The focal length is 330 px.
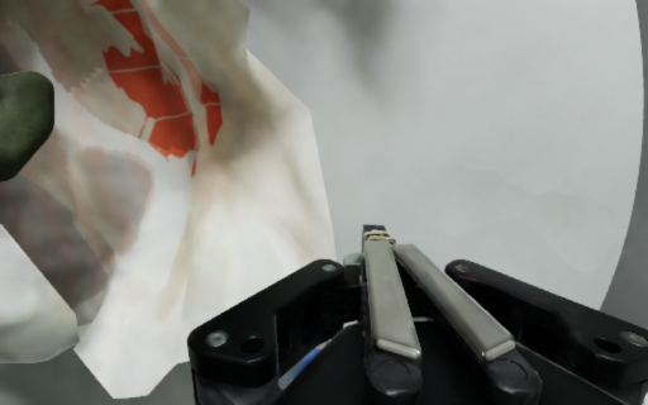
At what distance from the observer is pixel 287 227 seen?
18.5cm

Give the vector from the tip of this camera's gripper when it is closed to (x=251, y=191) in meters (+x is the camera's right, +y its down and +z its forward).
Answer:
(-0.068, -0.027, 0.021)

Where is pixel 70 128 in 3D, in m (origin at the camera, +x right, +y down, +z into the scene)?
(-0.184, -0.054, 0.236)

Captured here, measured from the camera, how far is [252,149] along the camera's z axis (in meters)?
0.192

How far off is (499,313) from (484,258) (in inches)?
7.47

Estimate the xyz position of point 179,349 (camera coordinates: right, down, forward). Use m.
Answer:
(-0.072, 0.073, 0.161)

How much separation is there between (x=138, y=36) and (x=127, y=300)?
18.0 centimetres

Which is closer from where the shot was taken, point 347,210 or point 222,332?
point 222,332

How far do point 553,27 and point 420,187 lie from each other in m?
0.142

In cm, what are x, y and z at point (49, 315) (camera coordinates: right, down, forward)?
(-15.3, 6.3, 18.2)

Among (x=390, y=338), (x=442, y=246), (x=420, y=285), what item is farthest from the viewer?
(x=442, y=246)

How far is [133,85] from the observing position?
22.9 centimetres

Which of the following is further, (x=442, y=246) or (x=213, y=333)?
(x=442, y=246)

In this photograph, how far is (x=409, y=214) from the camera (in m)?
0.271

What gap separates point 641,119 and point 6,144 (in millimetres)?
421

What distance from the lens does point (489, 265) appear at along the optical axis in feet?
0.953

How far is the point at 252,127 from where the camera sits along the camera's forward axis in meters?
0.191

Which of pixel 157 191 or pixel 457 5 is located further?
pixel 157 191

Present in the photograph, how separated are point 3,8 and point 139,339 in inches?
9.04

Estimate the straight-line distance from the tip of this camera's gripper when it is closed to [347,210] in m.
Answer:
0.097

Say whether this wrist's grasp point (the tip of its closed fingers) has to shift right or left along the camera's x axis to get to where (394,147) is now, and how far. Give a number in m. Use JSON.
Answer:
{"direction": "right", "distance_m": 0.029}

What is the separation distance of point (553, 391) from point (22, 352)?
26.2cm

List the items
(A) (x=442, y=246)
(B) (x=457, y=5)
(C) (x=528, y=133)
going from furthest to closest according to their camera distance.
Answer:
(A) (x=442, y=246)
(C) (x=528, y=133)
(B) (x=457, y=5)

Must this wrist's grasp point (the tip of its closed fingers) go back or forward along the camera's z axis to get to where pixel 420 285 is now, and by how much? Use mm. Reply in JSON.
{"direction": "back", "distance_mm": 73}

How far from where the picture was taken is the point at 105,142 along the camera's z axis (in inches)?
9.44

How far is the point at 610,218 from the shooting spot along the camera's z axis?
27.9cm

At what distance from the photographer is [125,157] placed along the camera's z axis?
0.244 metres
